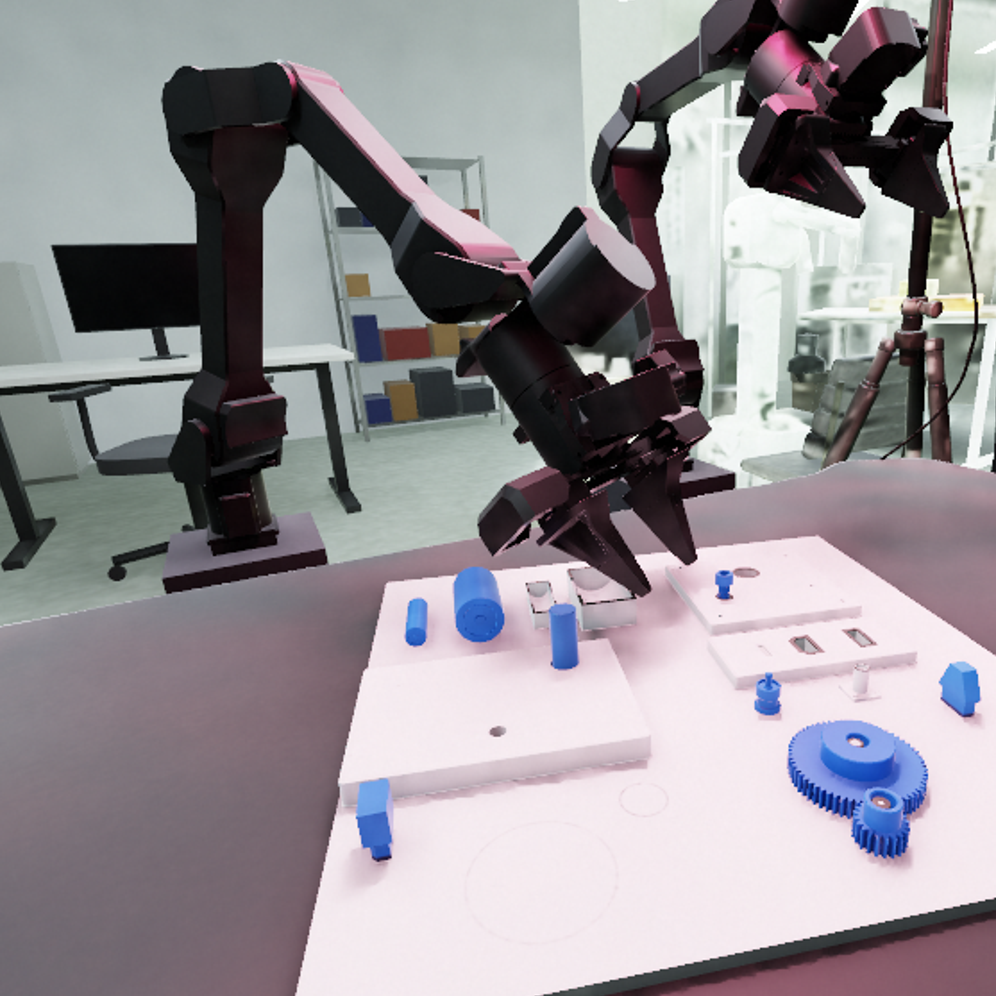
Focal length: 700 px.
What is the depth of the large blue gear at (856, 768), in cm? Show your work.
Actual size ≈ 6.2 cm
Endpoints: (788, 768), (927, 768)
Apparent size = 927 - 788 = 139 px
Distance = focal length × actual size / apparent size = 700 × 6.2 / 139 = 31.2 cm
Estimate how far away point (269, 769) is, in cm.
36.6
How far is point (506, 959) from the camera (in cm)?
25.0
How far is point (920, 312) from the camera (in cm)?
93.7
